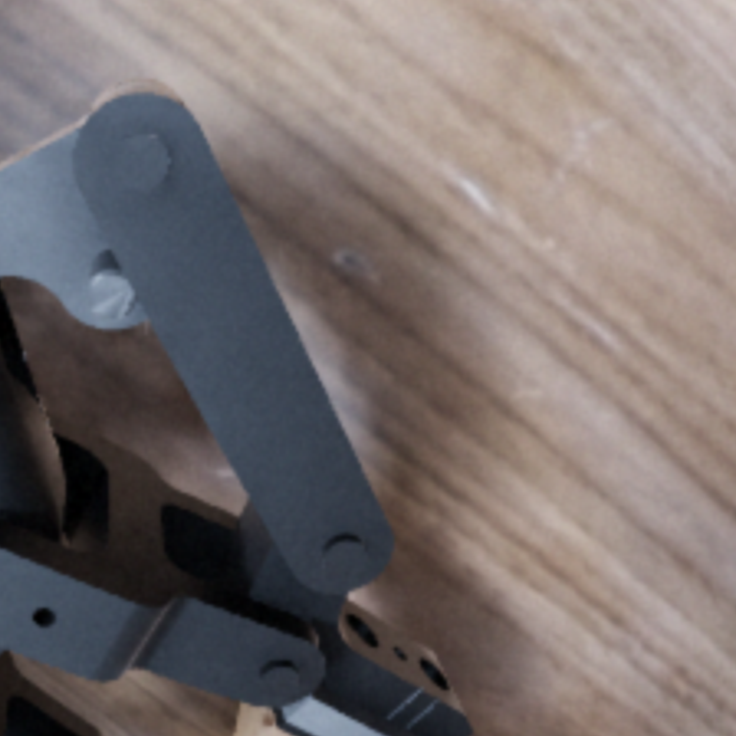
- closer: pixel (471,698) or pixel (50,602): Pixel (50,602)
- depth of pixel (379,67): 13.8 cm
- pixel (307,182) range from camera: 14.1 cm
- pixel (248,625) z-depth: 9.4 cm
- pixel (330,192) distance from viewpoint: 14.2 cm
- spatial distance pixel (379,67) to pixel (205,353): 7.8 cm
